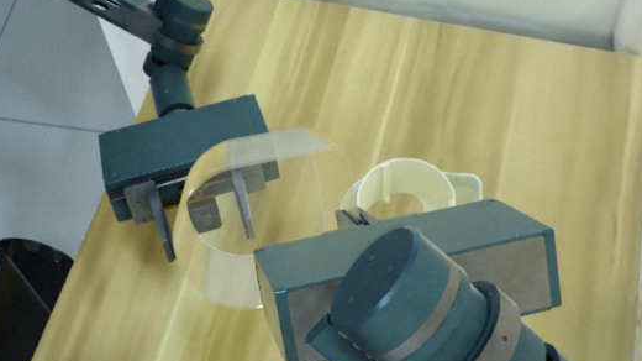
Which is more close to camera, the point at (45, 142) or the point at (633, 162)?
The point at (633, 162).

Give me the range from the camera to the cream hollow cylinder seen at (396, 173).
824 mm.

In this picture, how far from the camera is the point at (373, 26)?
1164 mm.

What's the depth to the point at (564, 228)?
1013 mm.

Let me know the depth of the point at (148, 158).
830 mm.

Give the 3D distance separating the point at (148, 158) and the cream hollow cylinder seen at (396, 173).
220 mm.

